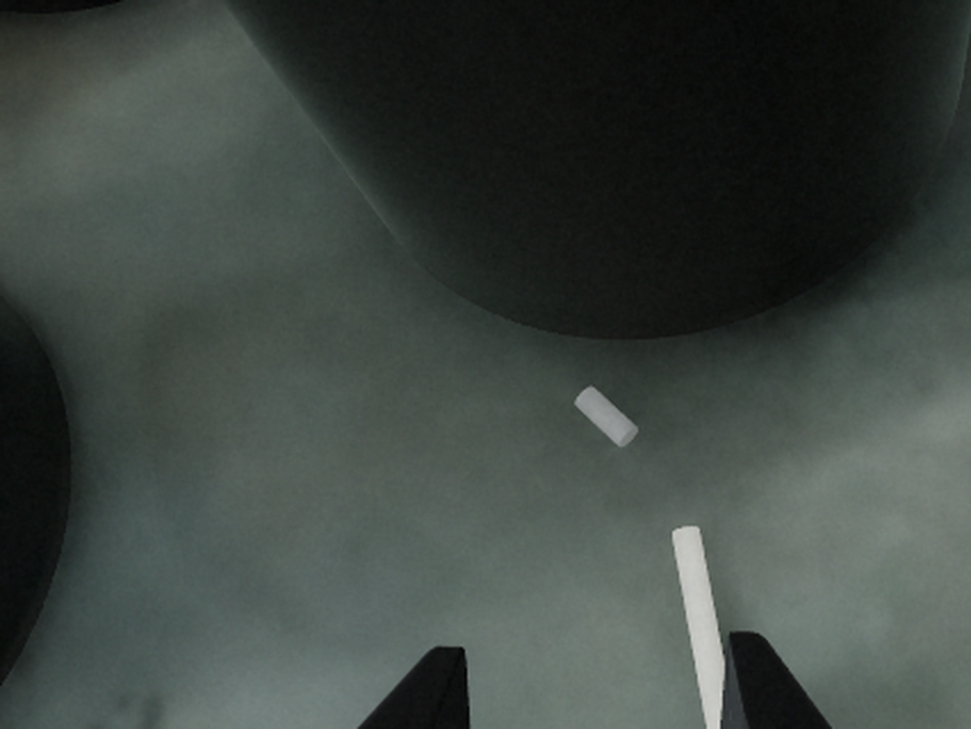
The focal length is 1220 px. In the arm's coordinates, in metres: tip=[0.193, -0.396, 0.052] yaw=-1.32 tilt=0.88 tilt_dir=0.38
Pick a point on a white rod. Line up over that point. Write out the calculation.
White rod: pixel (712, 684)
Where the gripper would land: (656, 728)
Offset right in the picture: about 0.008 m
Offset up in the picture: about 0.005 m
Picture right, in the arm's axes = (cos(yaw), sin(yaw)) = (cos(-1.32), sin(-1.32)) = (0.248, -0.969)
Picture up, in the arm's axes = (-sin(yaw), cos(yaw)) = (0.969, 0.248)
Move = offset right * picture right + offset up * picture up = 0.008 * (0.248, -0.969) + 0.005 * (0.969, 0.248) = (0.007, -0.007) m
New position = tip + move = (0.193, -0.396) + (0.007, -0.007) = (0.200, -0.403) m
Length of the move = sqrt(0.007^2 + (-0.007)^2) = 0.010 m
Lined up already (within 0.02 m)? 0.010 < 0.02, so yes
